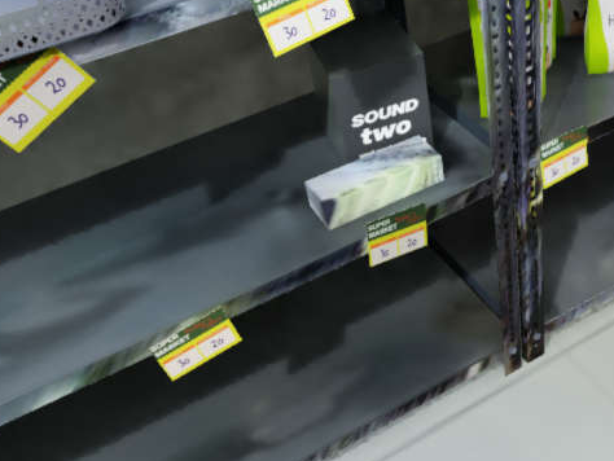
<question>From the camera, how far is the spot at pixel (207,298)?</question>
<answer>1.05 meters</answer>
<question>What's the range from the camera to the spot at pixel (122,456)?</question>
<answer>1.37 meters</answer>
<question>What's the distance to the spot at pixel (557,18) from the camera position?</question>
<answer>1.34 meters</answer>
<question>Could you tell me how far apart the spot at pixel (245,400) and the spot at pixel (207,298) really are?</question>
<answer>0.41 meters</answer>
